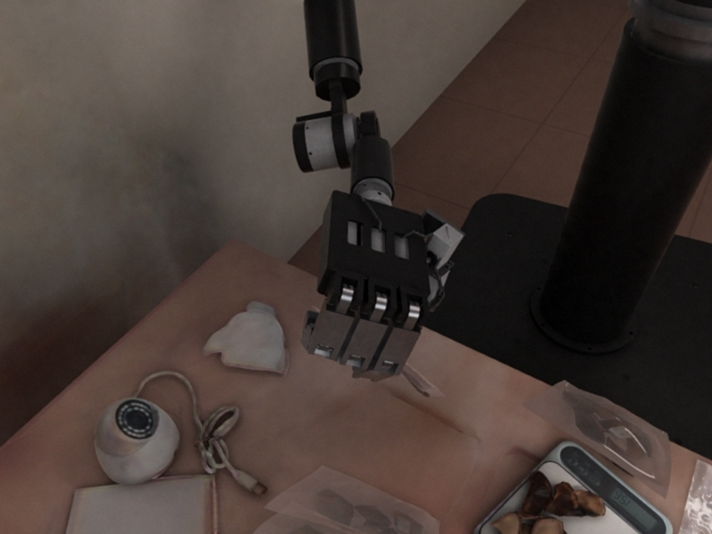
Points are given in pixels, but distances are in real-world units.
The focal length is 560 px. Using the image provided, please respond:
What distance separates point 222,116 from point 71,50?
15.46 inches

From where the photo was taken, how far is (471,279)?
113.8 cm

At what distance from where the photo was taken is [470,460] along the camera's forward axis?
0.654m

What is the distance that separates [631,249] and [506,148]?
1.337 metres

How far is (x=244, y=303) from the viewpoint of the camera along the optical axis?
832 mm

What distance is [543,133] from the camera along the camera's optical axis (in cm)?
215.0

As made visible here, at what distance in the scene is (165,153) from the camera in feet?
3.720

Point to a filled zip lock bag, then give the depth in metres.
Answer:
(410,375), 0.598 metres

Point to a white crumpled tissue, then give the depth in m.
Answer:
[255,335], 0.748 m

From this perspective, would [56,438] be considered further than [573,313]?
No

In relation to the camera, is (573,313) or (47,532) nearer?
(47,532)

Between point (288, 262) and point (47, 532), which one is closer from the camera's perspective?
point (47, 532)

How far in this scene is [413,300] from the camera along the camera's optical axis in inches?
20.09

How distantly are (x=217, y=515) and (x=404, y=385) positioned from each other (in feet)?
0.887

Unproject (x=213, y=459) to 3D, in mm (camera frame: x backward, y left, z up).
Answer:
(-654, 167, -225)

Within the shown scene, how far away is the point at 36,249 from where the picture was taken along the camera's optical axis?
951 millimetres

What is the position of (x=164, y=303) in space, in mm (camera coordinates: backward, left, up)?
(-838, 288, -55)

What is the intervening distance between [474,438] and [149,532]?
14.98 inches

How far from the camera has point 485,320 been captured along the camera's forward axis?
1.065 m
